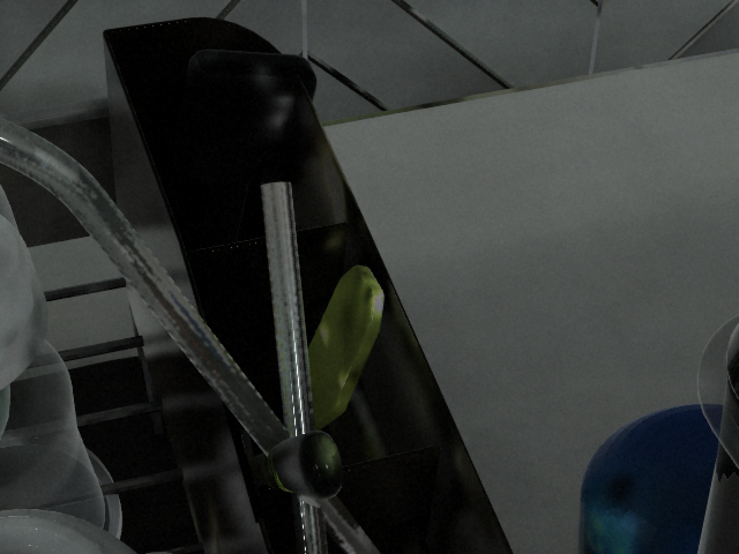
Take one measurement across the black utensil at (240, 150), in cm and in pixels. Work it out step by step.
Physical span ≈ 3.8 cm
Edges: (175, 139), (290, 159)
Span in the image = √((290 − 175)² + (159 − 139)²) = 117 px
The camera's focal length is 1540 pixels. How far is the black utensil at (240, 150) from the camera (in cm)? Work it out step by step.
Depth = focal length × physical span / span in the image = 1540 × 3.8 / 117 = 50.0 cm
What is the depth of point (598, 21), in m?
0.743
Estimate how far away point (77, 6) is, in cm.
65.2
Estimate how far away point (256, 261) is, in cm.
44.1
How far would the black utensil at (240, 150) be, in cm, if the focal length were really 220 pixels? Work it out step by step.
Depth = focal length × physical span / span in the image = 220 × 3.8 / 117 = 7.1 cm
